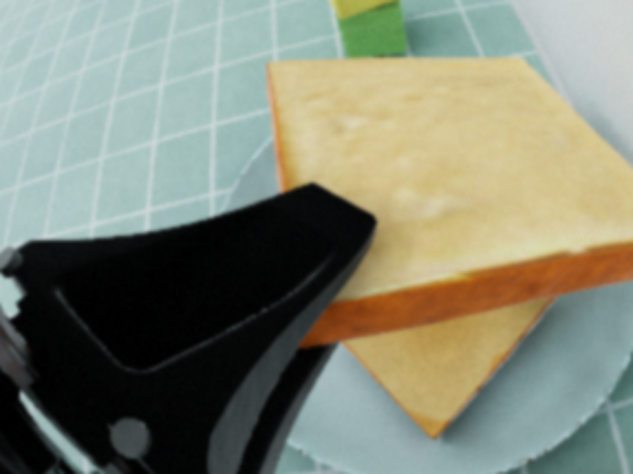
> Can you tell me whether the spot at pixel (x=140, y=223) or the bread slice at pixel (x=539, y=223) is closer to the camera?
bread slice at pixel (x=539, y=223)
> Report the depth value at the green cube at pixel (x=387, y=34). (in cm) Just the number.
25.5
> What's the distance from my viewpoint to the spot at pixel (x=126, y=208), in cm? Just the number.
27.1
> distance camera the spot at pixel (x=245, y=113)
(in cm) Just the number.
27.8
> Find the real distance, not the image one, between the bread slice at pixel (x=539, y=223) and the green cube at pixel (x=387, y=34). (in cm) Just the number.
17.4
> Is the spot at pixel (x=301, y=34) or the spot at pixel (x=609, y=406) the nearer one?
spot at pixel (x=609, y=406)
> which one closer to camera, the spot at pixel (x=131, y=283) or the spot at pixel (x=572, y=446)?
spot at pixel (x=131, y=283)
